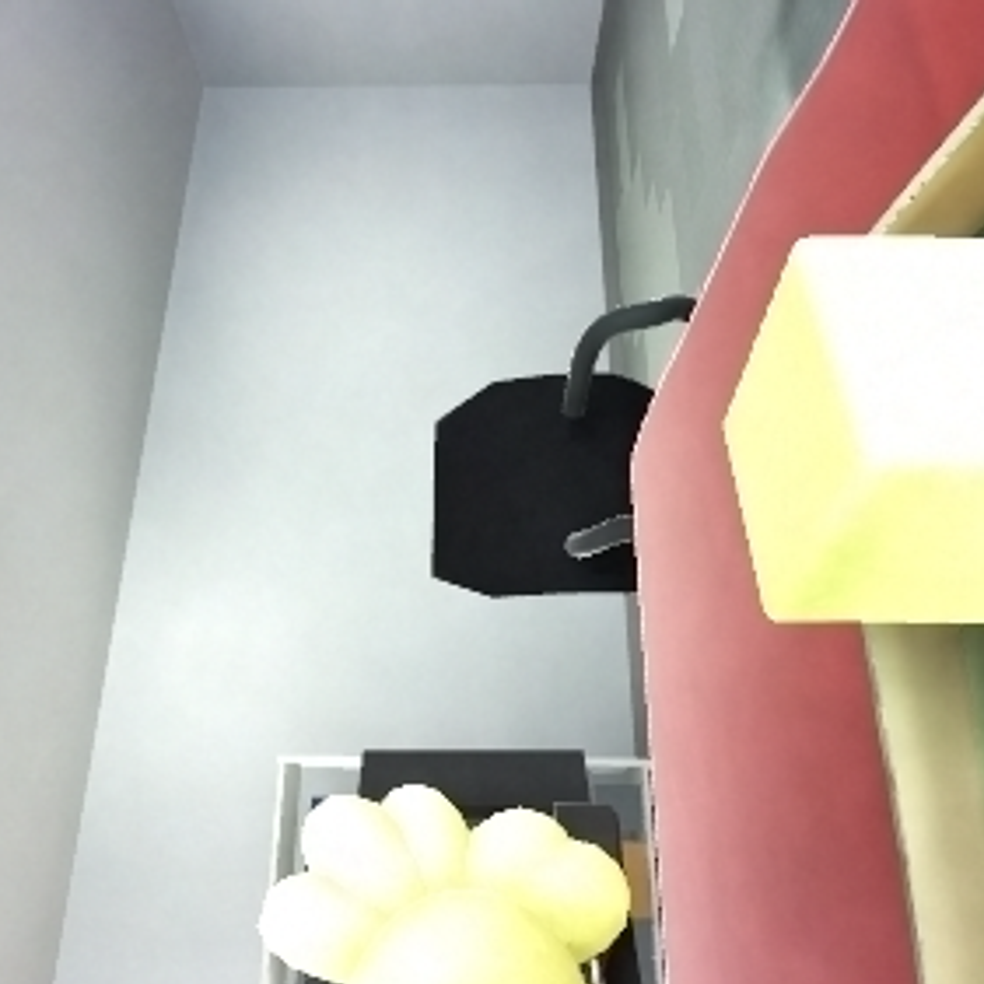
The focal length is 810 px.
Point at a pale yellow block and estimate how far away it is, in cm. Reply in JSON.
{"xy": [947, 383], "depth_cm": 14.4}
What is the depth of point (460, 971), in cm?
15.4
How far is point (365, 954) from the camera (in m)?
0.168
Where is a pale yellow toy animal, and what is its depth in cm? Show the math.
Position in the image: (383, 912)
Edge pixels: (267, 896), (630, 896)
Size in the image = 630 - 267 = 363 px
Actual size: about 8.1 cm
Distance = focal length * actual size / size in the image = 810 * 8.1 / 363 = 18.1 cm
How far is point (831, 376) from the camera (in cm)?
15.0
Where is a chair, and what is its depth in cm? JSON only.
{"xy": [548, 495], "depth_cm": 161.5}
